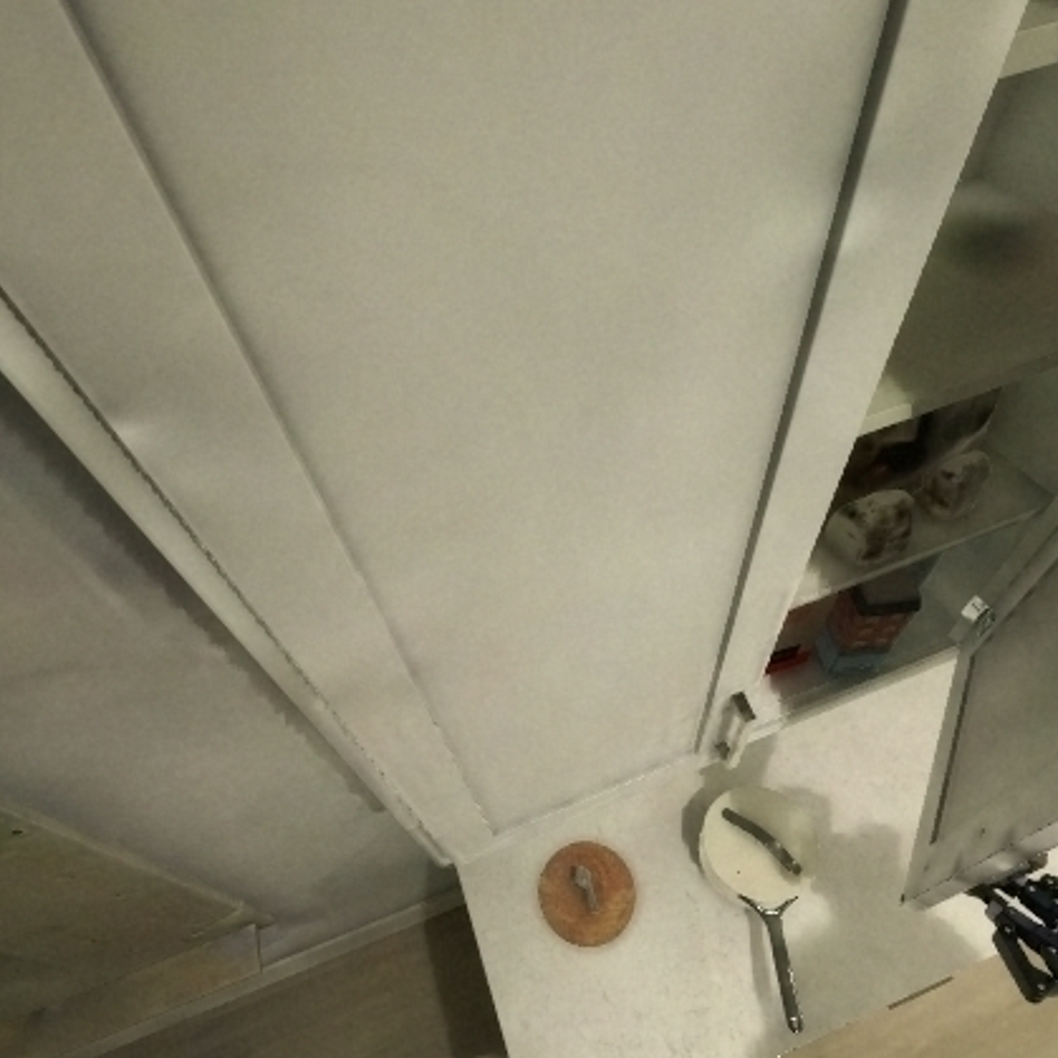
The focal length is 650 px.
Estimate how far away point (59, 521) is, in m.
0.624
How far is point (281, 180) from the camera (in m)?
0.215
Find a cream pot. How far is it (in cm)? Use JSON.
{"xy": [789, 998], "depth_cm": 102.5}
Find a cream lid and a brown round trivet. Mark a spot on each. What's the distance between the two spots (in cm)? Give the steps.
Cream lid: pixel (771, 854), depth ≈ 115.8 cm
Brown round trivet: pixel (559, 887), depth ≈ 126.0 cm
Offset in the image plane ≈ 38.8 cm
Depth offset = 126.0 - 115.8 = 10.2 cm
Distance = sqrt(offset in the image plane^2 + depth offset^2) = sqrt(38.8^2 + 10.2^2) = 40.1 cm
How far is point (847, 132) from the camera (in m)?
0.270
